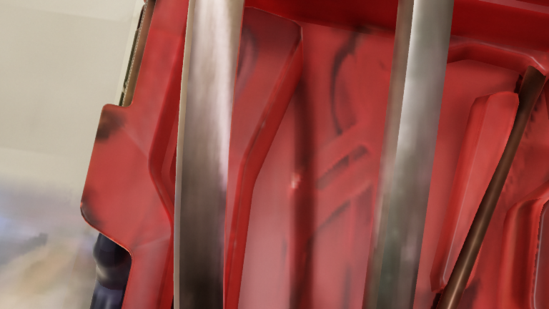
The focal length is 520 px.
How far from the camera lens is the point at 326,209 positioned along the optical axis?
209 mm

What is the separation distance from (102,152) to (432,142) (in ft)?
0.330

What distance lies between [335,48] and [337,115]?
32mm

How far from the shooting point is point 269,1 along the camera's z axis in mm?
226

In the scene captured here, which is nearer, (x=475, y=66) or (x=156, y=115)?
(x=156, y=115)

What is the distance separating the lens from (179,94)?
17.6 centimetres

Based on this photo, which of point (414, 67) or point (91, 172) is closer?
point (414, 67)

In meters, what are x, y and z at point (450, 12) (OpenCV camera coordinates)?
(0.031, -0.025, 0.091)

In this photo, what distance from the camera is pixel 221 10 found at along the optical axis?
8.0 centimetres

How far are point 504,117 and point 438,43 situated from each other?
146 millimetres

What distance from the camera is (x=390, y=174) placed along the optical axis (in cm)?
9.4

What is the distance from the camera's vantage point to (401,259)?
0.096m

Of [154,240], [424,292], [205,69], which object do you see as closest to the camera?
[205,69]

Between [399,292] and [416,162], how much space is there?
25 millimetres

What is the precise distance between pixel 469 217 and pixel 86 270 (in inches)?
6.25

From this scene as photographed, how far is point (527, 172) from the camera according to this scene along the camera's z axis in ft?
0.732

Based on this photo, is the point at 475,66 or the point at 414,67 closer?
the point at 414,67

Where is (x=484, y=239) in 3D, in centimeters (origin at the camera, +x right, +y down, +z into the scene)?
(8.6, 3.5, 21.2)

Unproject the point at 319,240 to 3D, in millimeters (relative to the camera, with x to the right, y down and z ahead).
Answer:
(18, 34, 205)

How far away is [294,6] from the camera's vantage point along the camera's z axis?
227 millimetres

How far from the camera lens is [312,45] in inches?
9.08

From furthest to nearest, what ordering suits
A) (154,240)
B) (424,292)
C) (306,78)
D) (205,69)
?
(306,78)
(424,292)
(154,240)
(205,69)

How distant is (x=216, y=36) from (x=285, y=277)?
5.38 inches
